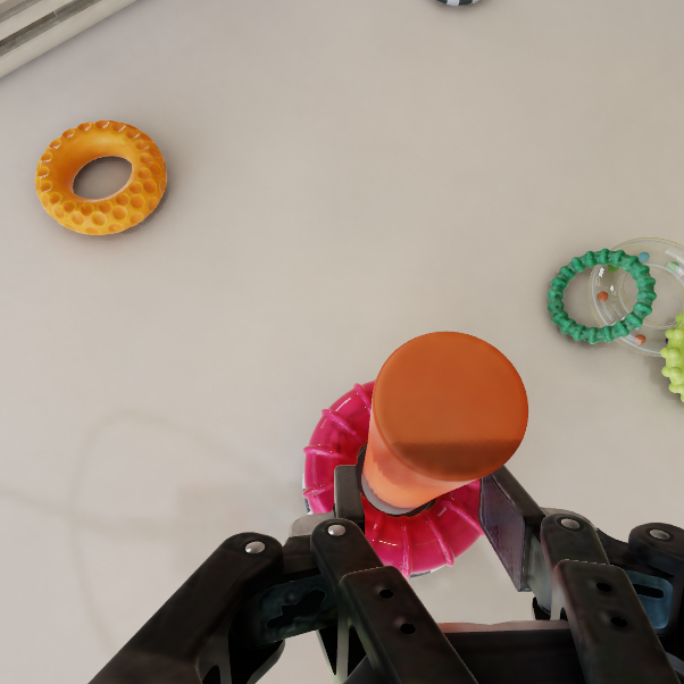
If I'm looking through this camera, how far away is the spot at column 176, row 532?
Roughly 30.0 centimeters.

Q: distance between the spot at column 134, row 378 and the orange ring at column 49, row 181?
Close to 14.8 centimeters.

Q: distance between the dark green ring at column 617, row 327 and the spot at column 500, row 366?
It's about 22.9 centimeters.

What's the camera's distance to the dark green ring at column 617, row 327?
It's about 32.3 centimeters away.

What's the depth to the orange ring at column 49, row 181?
I'd say 35.6 centimeters.

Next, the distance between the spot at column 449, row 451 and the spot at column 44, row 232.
Roughly 35.5 centimeters in a straight line.

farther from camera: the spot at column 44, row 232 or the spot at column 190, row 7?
The spot at column 190, row 7.

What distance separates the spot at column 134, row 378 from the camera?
Close to 33.3 centimeters.

